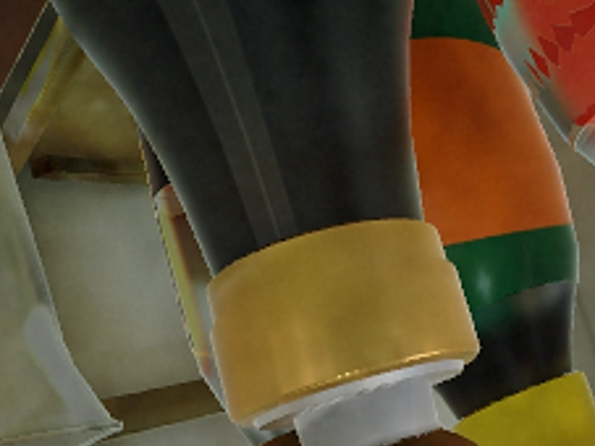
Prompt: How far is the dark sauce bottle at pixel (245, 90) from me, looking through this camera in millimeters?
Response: 102

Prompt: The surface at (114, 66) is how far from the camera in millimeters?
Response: 116

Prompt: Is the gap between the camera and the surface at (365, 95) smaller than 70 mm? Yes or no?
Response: No

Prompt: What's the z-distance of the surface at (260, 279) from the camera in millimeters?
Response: 98

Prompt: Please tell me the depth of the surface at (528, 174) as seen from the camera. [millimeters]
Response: 214

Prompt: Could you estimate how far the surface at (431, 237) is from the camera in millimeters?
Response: 104

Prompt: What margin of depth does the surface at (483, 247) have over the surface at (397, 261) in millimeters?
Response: 112

